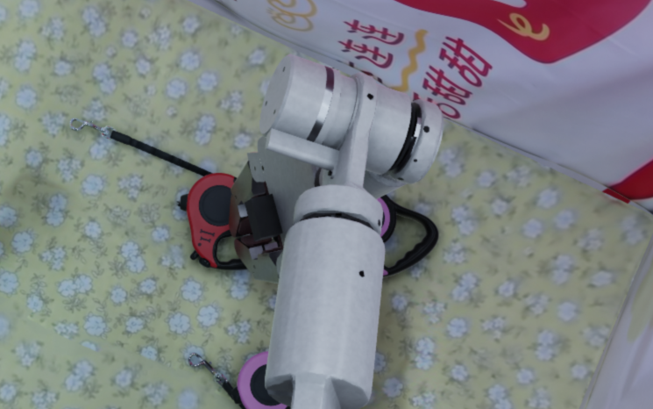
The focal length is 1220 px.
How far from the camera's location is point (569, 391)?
1.424 metres

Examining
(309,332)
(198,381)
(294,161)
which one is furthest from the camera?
(198,381)

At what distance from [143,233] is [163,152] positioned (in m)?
0.098

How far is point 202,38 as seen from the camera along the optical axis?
4.804 feet

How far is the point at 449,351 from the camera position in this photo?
1.420 m

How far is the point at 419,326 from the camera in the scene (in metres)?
1.423

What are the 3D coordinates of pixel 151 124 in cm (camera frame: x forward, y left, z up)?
(144.0, 20.7, 9.5)

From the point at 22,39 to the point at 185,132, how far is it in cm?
22.4

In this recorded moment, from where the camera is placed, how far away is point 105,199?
141.9cm

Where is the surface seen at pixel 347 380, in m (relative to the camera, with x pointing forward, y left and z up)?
(0.799, -0.014, -0.115)

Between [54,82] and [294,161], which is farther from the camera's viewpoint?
[54,82]

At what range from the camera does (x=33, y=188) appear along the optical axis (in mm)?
1415

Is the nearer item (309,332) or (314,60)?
(309,332)

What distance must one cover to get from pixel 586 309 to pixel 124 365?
21.42 inches

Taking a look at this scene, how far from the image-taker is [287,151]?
35.26 inches

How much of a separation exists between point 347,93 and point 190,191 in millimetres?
519

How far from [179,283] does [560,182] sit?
472 mm

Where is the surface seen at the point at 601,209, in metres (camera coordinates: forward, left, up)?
(1.467, -0.332, -0.006)

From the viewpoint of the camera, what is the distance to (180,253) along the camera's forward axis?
1.415 metres

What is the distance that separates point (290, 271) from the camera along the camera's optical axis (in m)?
0.844

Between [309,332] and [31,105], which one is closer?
[309,332]

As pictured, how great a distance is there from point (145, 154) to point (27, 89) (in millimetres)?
158

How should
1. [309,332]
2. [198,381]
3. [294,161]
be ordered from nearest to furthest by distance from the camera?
[309,332] < [294,161] < [198,381]
